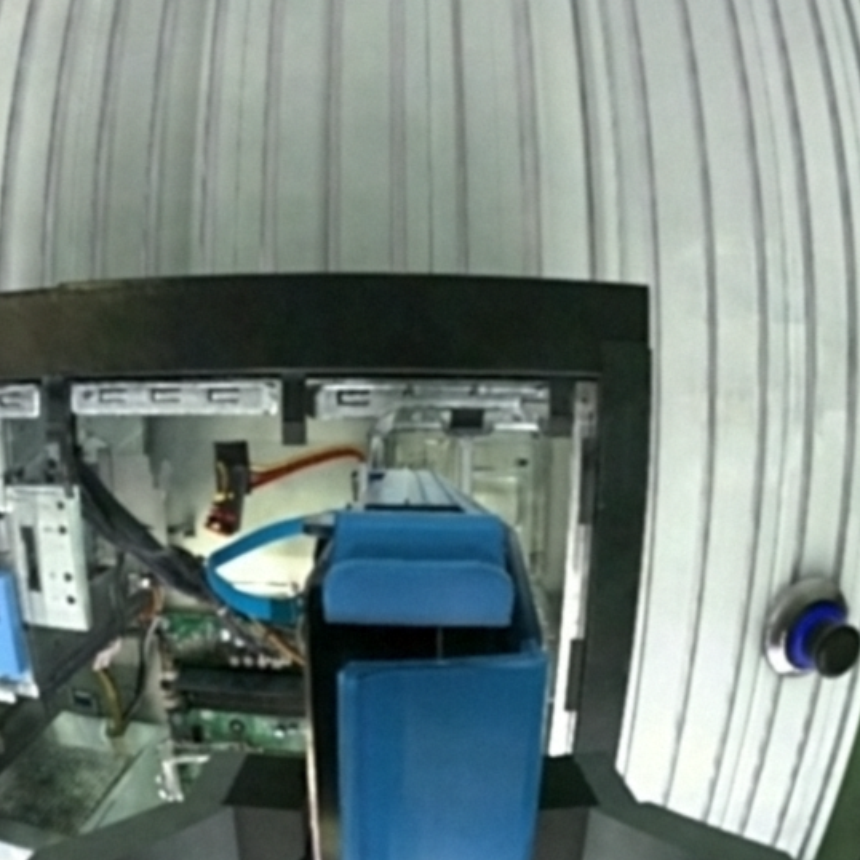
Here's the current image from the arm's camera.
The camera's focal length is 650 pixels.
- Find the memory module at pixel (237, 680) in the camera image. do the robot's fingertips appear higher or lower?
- lower
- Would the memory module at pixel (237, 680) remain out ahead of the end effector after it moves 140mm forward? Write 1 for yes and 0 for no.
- 1
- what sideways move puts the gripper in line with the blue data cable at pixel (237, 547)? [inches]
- left by 2.8in
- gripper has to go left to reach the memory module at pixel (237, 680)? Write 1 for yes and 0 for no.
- 1
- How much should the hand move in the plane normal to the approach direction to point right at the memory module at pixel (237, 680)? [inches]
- left by 4.1in, down by 3.9in
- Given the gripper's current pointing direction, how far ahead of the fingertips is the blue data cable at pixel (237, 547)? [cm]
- ~18.0cm
